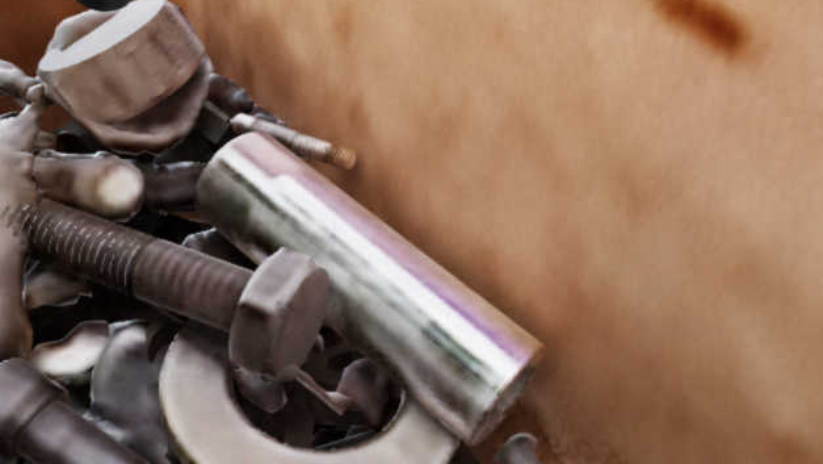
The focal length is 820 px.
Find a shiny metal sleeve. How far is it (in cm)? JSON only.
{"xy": [250, 171], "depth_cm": 13.6}
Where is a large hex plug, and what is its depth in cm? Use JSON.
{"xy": [141, 54], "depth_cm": 13.4}
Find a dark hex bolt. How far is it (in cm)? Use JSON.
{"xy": [240, 302], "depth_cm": 11.2}
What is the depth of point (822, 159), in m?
0.080
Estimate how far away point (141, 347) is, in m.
0.130
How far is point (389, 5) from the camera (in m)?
0.129
